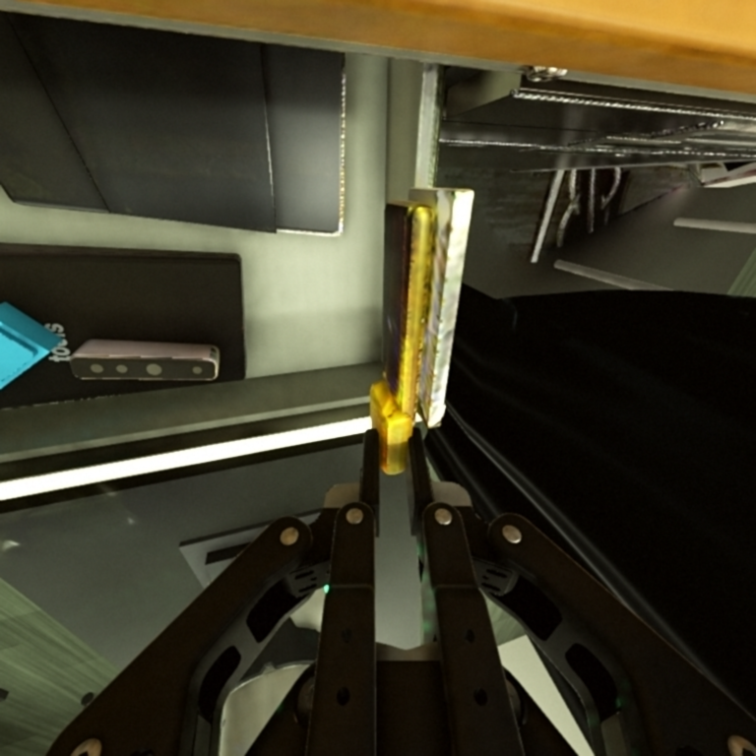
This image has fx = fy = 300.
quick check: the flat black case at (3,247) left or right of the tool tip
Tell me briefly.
I'd say left.
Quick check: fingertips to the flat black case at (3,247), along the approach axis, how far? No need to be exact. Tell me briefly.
Close to 4 inches.
